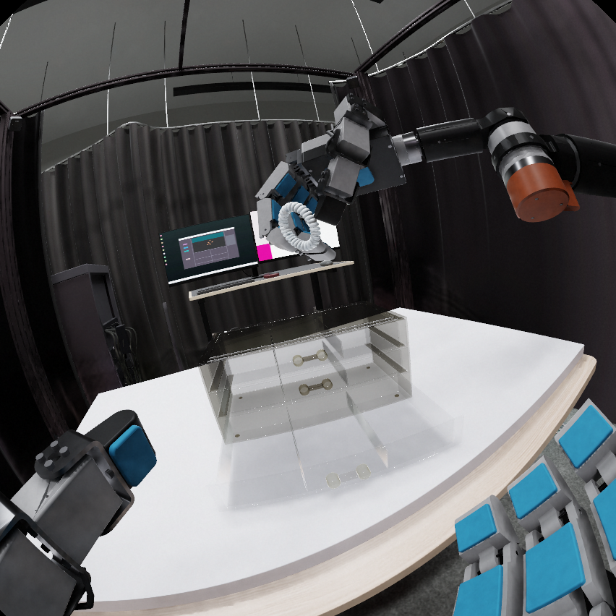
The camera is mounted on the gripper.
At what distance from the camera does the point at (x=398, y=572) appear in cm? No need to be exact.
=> The camera is 14cm from the point at (x=398, y=572).
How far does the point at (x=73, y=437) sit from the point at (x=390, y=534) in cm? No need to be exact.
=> Looks like 22cm.
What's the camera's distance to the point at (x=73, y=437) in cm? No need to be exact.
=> Depth: 8cm.
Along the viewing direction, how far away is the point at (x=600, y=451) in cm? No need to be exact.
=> 6cm or so.
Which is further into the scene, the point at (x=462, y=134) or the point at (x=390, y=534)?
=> The point at (x=462, y=134), it's more distant.
